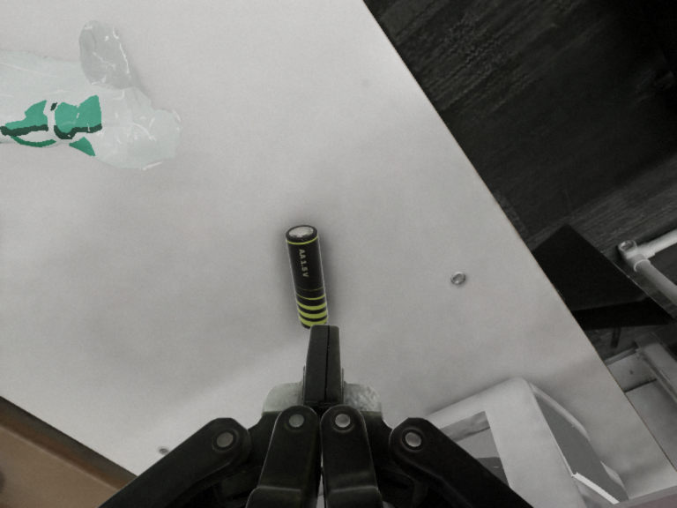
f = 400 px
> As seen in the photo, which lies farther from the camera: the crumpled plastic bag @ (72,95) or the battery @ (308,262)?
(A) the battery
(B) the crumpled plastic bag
A
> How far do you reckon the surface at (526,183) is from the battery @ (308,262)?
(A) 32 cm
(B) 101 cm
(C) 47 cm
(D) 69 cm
B
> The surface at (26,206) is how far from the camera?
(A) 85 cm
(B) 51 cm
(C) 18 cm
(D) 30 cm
C
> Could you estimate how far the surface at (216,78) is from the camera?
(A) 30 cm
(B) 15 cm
B
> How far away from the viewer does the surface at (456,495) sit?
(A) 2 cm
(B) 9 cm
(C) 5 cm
B
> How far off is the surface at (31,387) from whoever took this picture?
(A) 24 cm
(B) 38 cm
A
